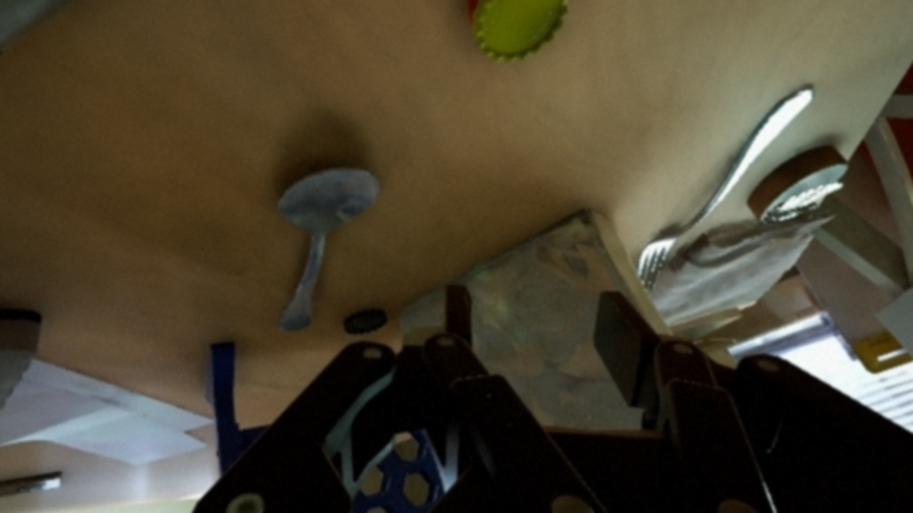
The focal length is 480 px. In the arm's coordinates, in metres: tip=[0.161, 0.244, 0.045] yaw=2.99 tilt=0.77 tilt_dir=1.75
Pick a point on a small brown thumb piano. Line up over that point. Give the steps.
Small brown thumb piano: at (801, 171)
Where the gripper would land: (455, 132)
Error right in the picture ≈ 0.245 m
Error up in the picture ≈ -0.090 m
Picture right, in the arm's axes = (cos(yaw), sin(yaw)) = (cos(2.99), sin(2.99)) = (-0.989, 0.151)
Picture up, in the arm's axes = (-sin(yaw), cos(yaw)) = (-0.151, -0.989)
Move = error right × picture right + error up × picture up = 0.245 × (-0.989, 0.151) + (-0.090) × (-0.151, -0.989) = (-0.229, 0.126) m
Goal = tip + move = (0.161, 0.244) + (-0.229, 0.126) = (-0.068, 0.370) m
Length of the move = √((-0.229)² + 0.126²) = 0.261 m
Already lined up (within 0.02 m)? 0.261 ≥ 0.02, so no
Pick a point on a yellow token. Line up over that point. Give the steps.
Yellow token: at (503, 18)
Where the gripper would land: (455, 132)
Error right in the picture ≈ 0.010 m
Error up in the picture ≈ 0.060 m
Picture right, in the arm's axes = (cos(yaw), sin(yaw)) = (cos(2.99), sin(2.99)) = (-0.989, 0.151)
Picture up, in the arm's axes = (-sin(yaw), cos(yaw)) = (-0.151, -0.989)
Move = error right × picture right + error up × picture up = 0.010 × (-0.989, 0.151) + 0.060 × (-0.151, -0.989) = (-0.019, -0.058) m
Goal = tip + move = (0.161, 0.244) + (-0.019, -0.058) = (0.142, 0.186) m
Length of the move = √((-0.019)² + (-0.058)²) = 0.061 m
Already lined up (within 0.02 m)? 0.061 ≥ 0.02, so no
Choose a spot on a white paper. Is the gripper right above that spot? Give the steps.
White paper: at (109, 425)
Where the gripper would land: (455, 132)
Error right in the picture ≈ -0.276 m
Error up in the picture ≈ -0.251 m
Picture right, in the arm's axes = (cos(yaw), sin(yaw)) = (cos(2.99), sin(2.99)) = (-0.989, 0.151)
Picture up, in the arm's axes = (-sin(yaw), cos(yaw)) = (-0.151, -0.989)
Move = error right × picture right + error up × picture up = -0.276 × (-0.989, 0.151) + (-0.251) × (-0.151, -0.989) = (0.311, 0.207) m
Goal = tip + move = (0.161, 0.244) + (0.311, 0.207) = (0.472, 0.451) m
Length of the move = √(0.311² + 0.207²) = 0.374 m
Lined up (within 0.02 m)? 0.374 ≥ 0.02, so no
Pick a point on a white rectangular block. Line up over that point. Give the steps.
White rectangular block: at (581, 393)
Where the gripper would land: (455, 132)
Error right in the picture ≈ 0.048 m
Error up in the picture ≈ -0.117 m
Picture right, in the arm's axes = (cos(yaw), sin(yaw)) = (cos(2.99), sin(2.99)) = (-0.989, 0.151)
Picture up, in the arm's axes = (-sin(yaw), cos(yaw)) = (-0.151, -0.989)
Move = error right × picture right + error up × picture up = 0.048 × (-0.989, 0.151) + (-0.117) × (-0.151, -0.989) = (-0.030, 0.123) m
Goal = tip + move = (0.161, 0.244) + (-0.030, 0.123) = (0.131, 0.367) m
Length of the move = √((-0.030)² + 0.123²) = 0.127 m
Already lined up (within 0.02 m)? 0.127 ≥ 0.02, so no
